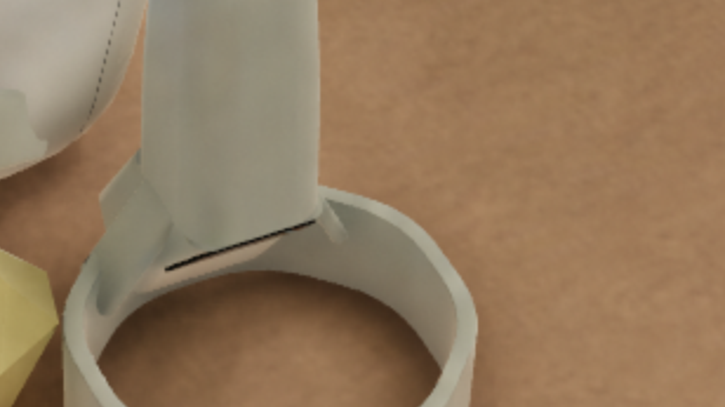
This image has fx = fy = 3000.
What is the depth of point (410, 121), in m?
0.756
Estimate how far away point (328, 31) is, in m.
0.779
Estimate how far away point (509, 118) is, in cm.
75.9
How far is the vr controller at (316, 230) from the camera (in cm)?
67.0
